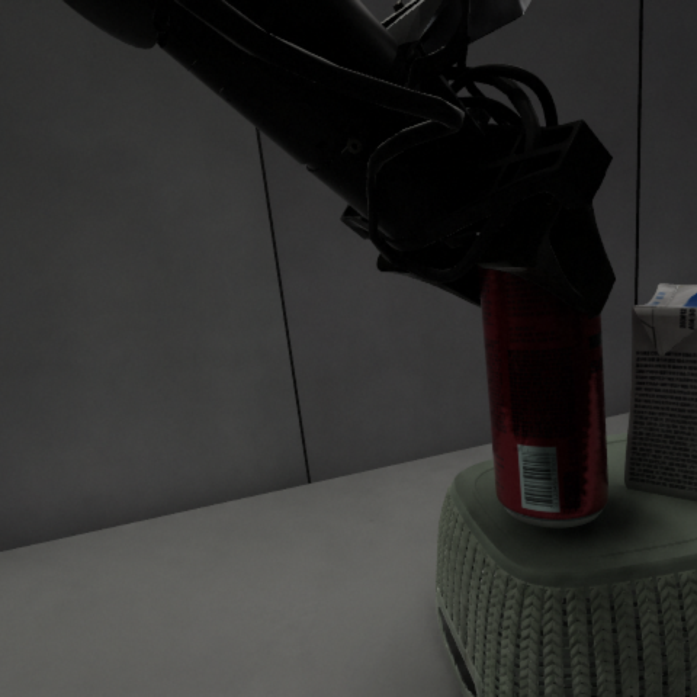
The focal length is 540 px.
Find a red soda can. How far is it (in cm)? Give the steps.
Pixel: (543, 331)
Opposite edges: (488, 399), (603, 390)
Span in pixels = √((603 - 488)² + (399 - 390)²) = 115 px
Physical span ≈ 5.5 cm
Depth = focal length × physical span / span in pixels = 540 × 5.5 / 115 = 25.8 cm
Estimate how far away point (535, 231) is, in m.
0.19
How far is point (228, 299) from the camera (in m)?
0.53
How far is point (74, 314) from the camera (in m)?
0.50
